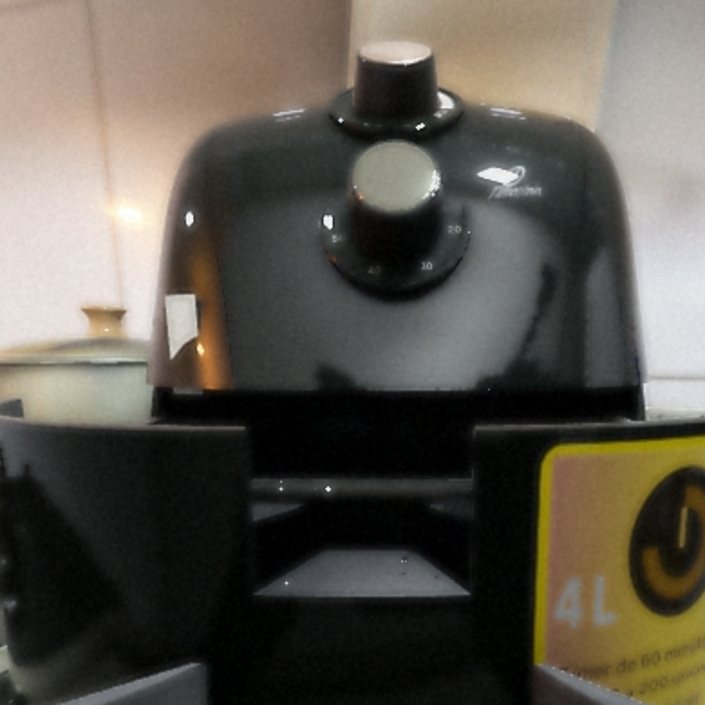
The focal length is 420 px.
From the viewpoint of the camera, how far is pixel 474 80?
1.548 ft

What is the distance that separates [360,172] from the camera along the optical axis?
0.504 ft

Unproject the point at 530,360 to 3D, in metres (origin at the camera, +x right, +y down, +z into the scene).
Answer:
(0.067, 0.005, 0.152)

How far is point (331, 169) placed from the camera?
0.594 feet

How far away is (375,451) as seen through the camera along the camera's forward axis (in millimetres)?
320

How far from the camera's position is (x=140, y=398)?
0.380 meters

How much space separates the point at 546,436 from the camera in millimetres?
79

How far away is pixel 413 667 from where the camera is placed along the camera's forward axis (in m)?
0.078

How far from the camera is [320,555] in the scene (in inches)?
3.90

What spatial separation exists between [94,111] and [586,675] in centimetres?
75.6

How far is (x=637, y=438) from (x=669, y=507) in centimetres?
1.9

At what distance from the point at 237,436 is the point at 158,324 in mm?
125

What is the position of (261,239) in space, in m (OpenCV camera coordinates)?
(-0.033, -0.040, 0.177)

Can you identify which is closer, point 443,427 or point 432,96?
point 432,96

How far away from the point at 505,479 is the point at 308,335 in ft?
0.333

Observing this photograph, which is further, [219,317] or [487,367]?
[219,317]

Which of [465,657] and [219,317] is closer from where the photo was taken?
[465,657]
